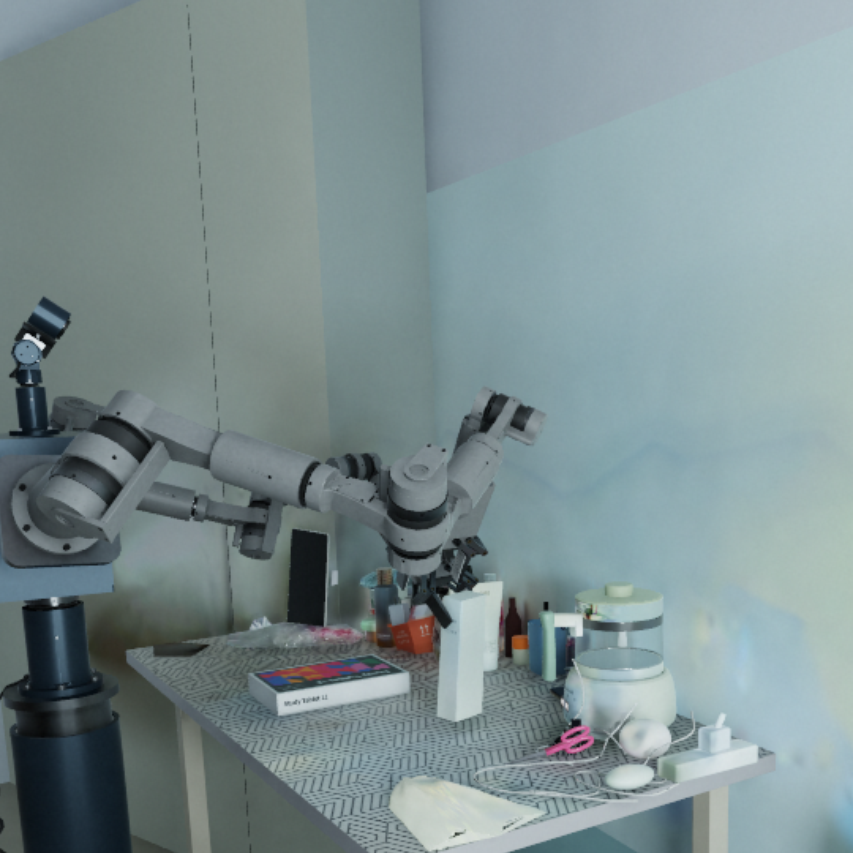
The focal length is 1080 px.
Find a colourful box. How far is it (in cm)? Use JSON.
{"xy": [332, 687], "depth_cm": 195.2}
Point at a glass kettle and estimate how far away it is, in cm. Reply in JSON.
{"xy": [637, 634], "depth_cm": 169.4}
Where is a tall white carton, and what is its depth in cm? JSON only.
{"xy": [462, 643], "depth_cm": 176.6}
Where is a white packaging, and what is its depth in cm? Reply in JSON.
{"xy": [427, 815], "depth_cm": 141.9}
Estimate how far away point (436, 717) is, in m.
1.876
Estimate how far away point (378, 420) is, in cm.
249.2
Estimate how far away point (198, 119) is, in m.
2.543
